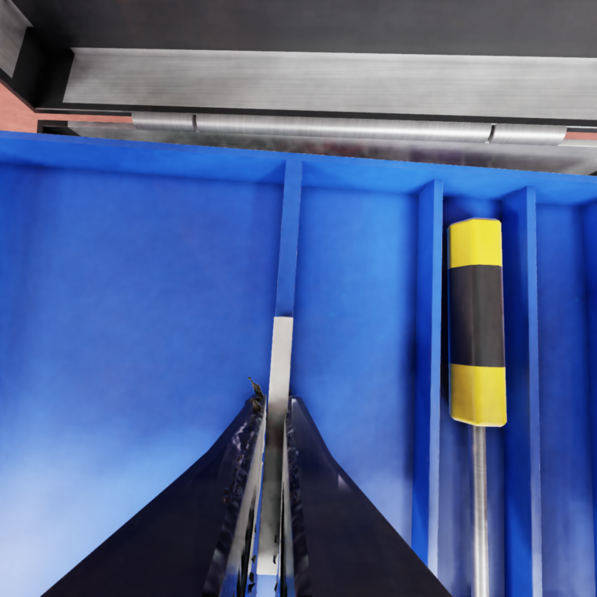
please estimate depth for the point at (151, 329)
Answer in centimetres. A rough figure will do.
10 centimetres
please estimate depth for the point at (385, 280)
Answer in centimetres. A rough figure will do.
11 centimetres
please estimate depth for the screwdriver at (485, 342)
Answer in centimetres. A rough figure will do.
9 centimetres
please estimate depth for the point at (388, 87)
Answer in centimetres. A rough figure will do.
11 centimetres
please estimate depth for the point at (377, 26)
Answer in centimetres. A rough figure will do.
10 centimetres
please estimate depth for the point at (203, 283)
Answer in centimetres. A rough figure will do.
10 centimetres
